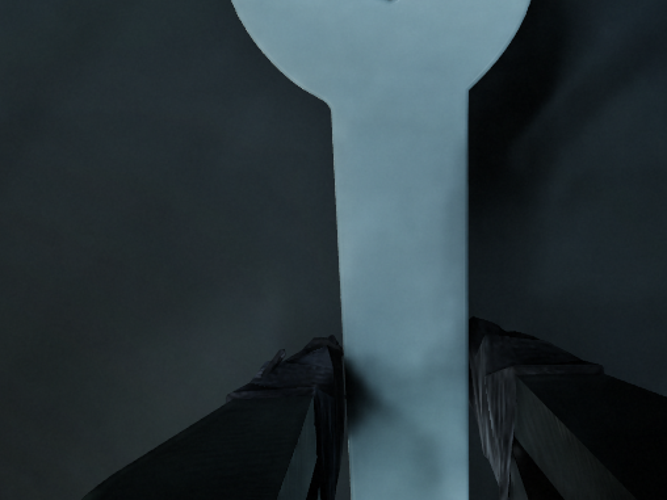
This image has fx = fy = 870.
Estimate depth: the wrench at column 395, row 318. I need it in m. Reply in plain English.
Seen from the camera, the wrench at column 395, row 318 lies at a depth of 0.135 metres.

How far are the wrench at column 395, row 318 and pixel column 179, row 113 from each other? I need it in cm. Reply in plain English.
The Euclidean distance from the wrench at column 395, row 318 to pixel column 179, row 113 measures 6.5 centimetres.

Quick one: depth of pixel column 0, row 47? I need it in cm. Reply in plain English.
From where the picture was taken, pixel column 0, row 47 is about 16.6 centimetres away.

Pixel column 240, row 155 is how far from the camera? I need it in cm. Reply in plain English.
Pixel column 240, row 155 lies at roughly 17.3 centimetres from the camera.

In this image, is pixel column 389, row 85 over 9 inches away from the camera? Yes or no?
No.

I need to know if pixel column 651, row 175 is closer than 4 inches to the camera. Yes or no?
No.

